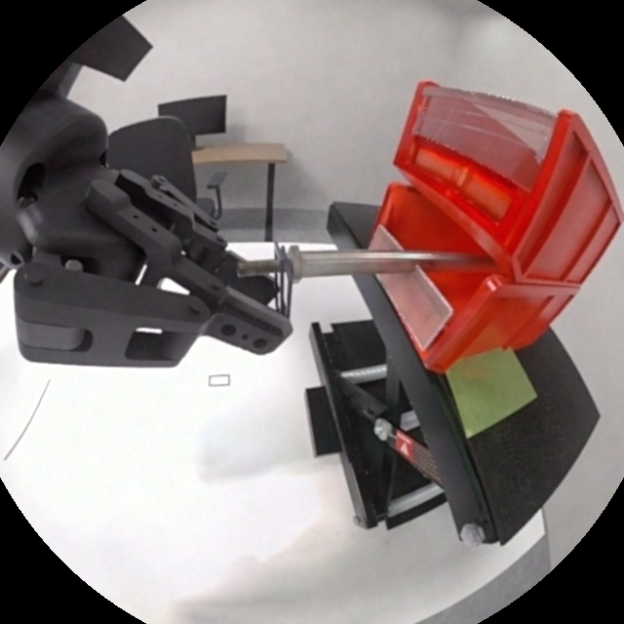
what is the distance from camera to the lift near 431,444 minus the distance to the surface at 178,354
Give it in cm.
By about 7.2 centimetres.

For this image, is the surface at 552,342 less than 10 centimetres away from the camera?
No.

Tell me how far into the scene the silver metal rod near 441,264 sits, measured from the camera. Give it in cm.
The silver metal rod near 441,264 sits about 12.7 centimetres away.

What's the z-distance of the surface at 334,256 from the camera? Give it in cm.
Around 11.0 centimetres.

